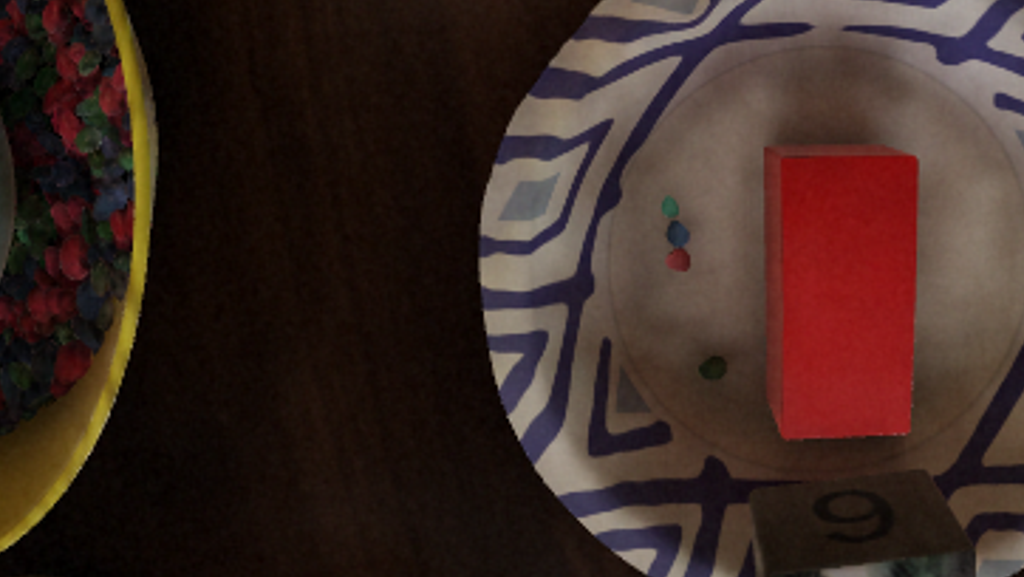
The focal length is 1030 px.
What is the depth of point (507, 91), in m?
0.218
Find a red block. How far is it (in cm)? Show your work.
Position in the image: (813, 207)
Edge pixels: (841, 144), (841, 438)
Span in pixels = 438 - 144 = 294 px
Actual span ≈ 6.1 cm
Depth = focal length · actual span / span in pixels = 1030 · 6.1 / 294 = 21.4 cm
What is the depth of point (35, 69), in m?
0.180
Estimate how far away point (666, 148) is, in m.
0.221
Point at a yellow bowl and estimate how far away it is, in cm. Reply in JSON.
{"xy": [15, 476], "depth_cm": 19.5}
